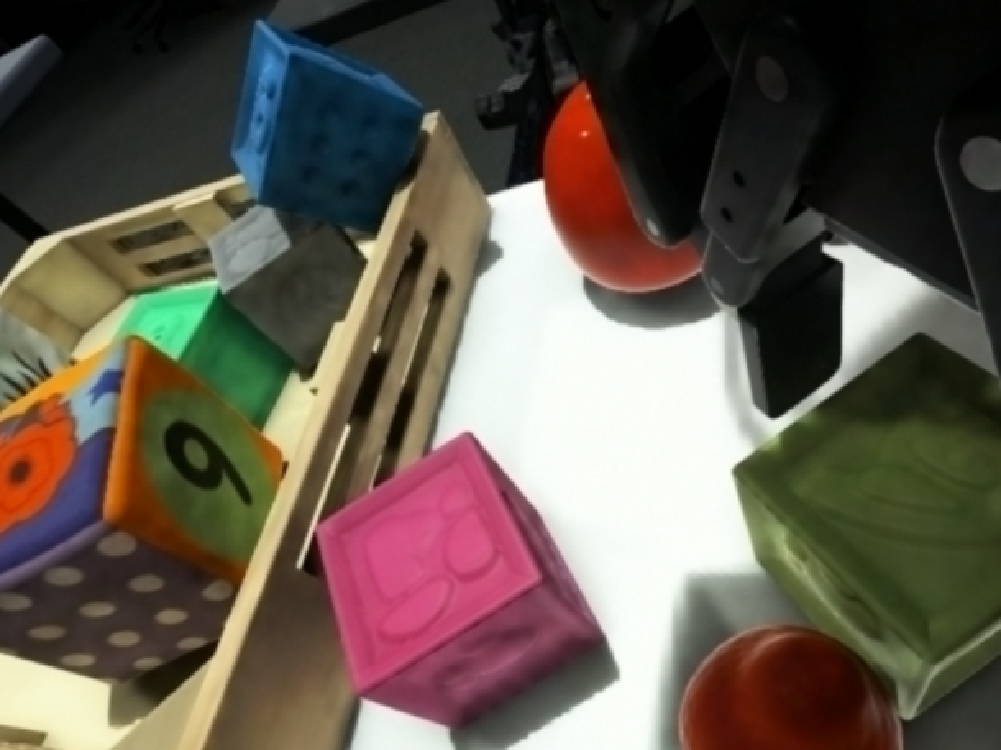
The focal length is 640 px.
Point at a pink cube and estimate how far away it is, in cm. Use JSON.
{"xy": [419, 563], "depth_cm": 16.7}
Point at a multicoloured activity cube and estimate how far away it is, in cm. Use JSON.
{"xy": [161, 493], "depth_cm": 19.6}
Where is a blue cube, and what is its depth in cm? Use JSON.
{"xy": [294, 128], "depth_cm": 23.8}
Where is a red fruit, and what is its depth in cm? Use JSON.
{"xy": [747, 734], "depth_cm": 12.5}
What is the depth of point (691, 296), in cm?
24.7
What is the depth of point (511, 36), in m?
0.374
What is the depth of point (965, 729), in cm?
14.8
